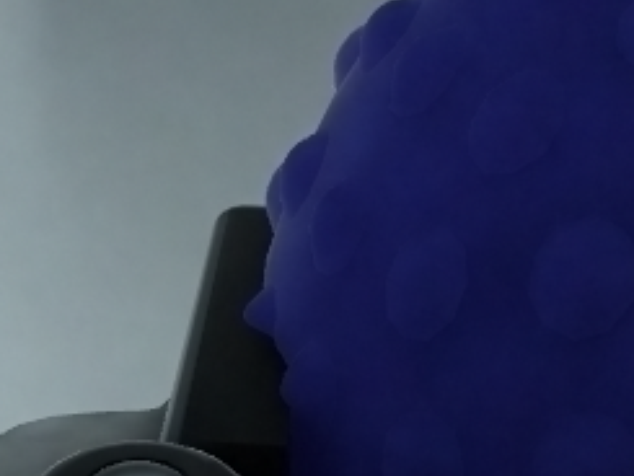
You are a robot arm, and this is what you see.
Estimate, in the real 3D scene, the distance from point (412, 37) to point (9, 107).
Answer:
Roughly 0.156m.
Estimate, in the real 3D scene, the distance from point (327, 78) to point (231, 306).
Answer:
Roughly 0.139m.
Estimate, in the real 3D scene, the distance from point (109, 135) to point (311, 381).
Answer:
Roughly 0.161m.
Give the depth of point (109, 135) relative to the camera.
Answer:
It's roughly 0.287m from the lens.
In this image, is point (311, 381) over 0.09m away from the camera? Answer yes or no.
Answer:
yes
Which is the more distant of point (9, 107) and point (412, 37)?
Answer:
Point (9, 107) is the farther one.
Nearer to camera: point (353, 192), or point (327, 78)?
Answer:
Point (353, 192) is nearer the lens.
